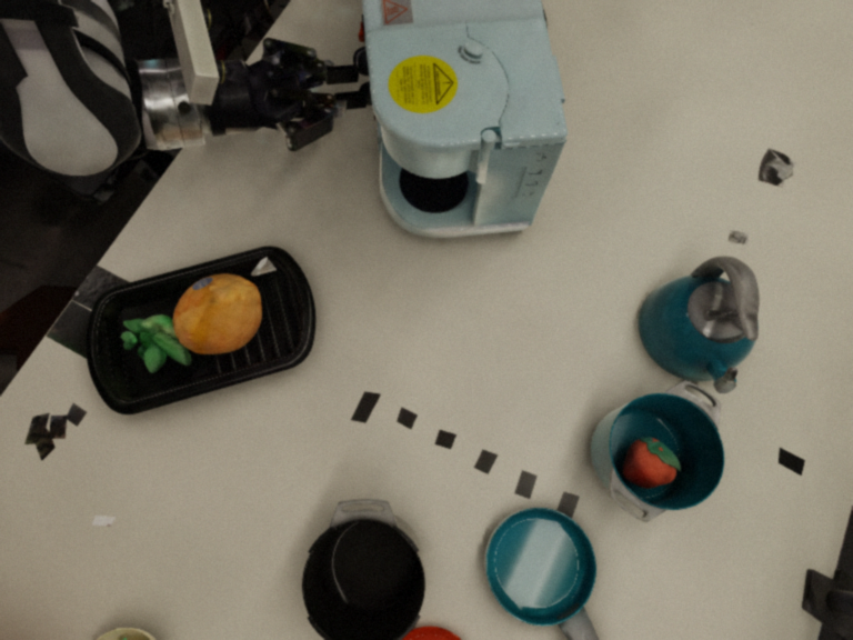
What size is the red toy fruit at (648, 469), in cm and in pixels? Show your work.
Physical size: about 5.1 cm
Endpoints: (640, 487), (662, 443)
Size in the image = sqrt((662 - 640)^2 + (487 - 443)^2) = 49 px
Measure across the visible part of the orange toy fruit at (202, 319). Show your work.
Physical size: about 16.2 cm
Endpoints: (123, 344), (260, 301)
Size in the image = sqrt((260 - 123)^2 + (344 - 301)^2) = 144 px
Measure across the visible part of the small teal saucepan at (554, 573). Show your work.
Physical size: about 11.2 cm
Endpoints: (486, 576), (596, 572)
Size in the image = sqrt((596 - 486)^2 + (576 - 572)^2) = 110 px
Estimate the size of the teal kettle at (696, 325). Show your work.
Physical size: about 14.8 cm
Endpoints: (674, 376), (728, 256)
Size in the image = sqrt((728 - 674)^2 + (376 - 256)^2) = 132 px
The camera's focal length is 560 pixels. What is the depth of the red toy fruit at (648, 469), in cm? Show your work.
Distance from the camera = focal length * physical size / size in the image = 560 * 5.1 / 49 = 58.3 cm
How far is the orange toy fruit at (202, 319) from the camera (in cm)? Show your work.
Distance from the camera = focal length * physical size / size in the image = 560 * 16.2 / 144 = 63.0 cm
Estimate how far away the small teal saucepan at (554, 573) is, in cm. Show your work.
Distance from the camera = focal length * physical size / size in the image = 560 * 11.2 / 110 = 57.0 cm
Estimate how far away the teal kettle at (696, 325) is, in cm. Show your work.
Distance from the camera = focal length * physical size / size in the image = 560 * 14.8 / 132 = 62.8 cm
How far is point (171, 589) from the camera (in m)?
0.585
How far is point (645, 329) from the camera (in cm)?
65.2
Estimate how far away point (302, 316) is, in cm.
64.2
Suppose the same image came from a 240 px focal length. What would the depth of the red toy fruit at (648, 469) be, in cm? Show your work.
Distance from the camera = focal length * physical size / size in the image = 240 * 5.1 / 49 = 25.0 cm
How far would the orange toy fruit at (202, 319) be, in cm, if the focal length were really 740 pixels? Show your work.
Distance from the camera = focal length * physical size / size in the image = 740 * 16.2 / 144 = 83.2 cm
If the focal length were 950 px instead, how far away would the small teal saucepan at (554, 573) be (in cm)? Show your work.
Distance from the camera = focal length * physical size / size in the image = 950 * 11.2 / 110 = 96.7 cm
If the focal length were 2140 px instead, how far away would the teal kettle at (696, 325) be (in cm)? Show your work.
Distance from the camera = focal length * physical size / size in the image = 2140 * 14.8 / 132 = 239.9 cm
